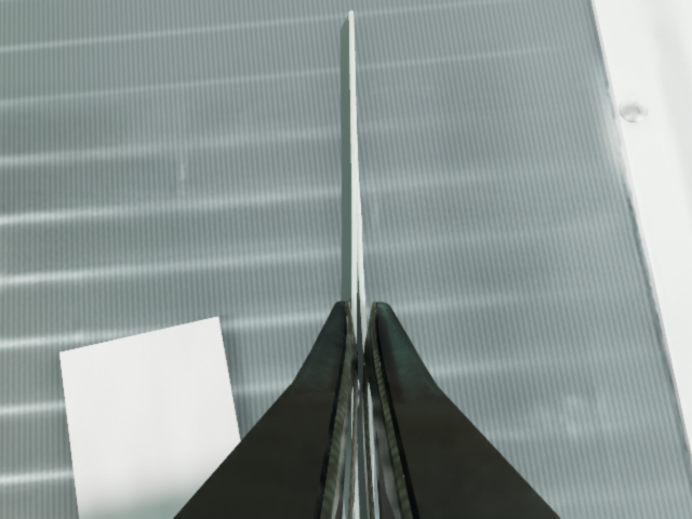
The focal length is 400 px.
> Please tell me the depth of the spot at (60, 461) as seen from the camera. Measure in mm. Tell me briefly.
Maybe 132mm.
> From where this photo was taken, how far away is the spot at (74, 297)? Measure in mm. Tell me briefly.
Maybe 140mm.
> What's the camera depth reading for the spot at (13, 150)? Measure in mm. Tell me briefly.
Close to 148mm.
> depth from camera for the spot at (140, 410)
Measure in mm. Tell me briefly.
I'd say 130mm.
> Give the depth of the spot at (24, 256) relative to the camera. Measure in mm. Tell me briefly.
142mm.
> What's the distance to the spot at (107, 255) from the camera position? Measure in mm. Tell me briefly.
The camera is 141mm from the spot at (107, 255).
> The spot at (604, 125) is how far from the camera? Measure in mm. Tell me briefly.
Around 143mm.
